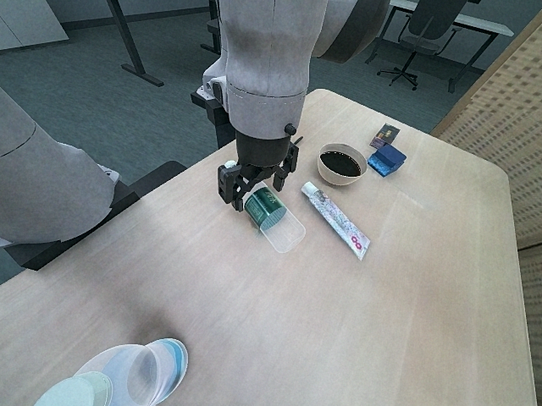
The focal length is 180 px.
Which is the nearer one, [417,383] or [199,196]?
[417,383]

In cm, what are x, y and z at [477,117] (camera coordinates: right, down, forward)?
(65.7, -27.4, 58.0)

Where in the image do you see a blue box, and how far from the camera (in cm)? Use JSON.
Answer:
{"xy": [384, 165], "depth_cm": 47.7}

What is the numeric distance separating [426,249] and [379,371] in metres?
0.252

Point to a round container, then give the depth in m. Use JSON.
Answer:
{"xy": [336, 160], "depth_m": 0.456}

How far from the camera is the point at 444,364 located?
0.271m

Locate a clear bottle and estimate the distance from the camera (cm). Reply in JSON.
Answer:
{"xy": [264, 206], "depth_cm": 31.7}

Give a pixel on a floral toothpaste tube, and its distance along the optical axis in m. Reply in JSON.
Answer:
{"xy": [320, 199], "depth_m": 0.383}

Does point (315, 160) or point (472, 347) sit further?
point (315, 160)

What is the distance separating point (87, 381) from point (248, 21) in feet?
0.832

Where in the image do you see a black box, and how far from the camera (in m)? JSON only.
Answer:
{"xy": [378, 141], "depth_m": 0.547}

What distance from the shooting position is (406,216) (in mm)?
423

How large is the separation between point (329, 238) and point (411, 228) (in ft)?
0.648

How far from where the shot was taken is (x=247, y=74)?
16.1 cm

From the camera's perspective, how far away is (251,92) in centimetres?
16.9

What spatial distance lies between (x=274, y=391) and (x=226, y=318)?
4.18 inches

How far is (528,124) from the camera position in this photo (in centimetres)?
52.5

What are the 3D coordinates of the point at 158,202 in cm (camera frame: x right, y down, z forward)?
(-22.6, -0.1, 36.6)

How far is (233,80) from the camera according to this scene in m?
0.172

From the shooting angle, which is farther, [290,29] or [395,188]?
[395,188]

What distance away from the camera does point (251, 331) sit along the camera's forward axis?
0.870 ft

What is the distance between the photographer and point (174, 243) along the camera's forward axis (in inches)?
12.76
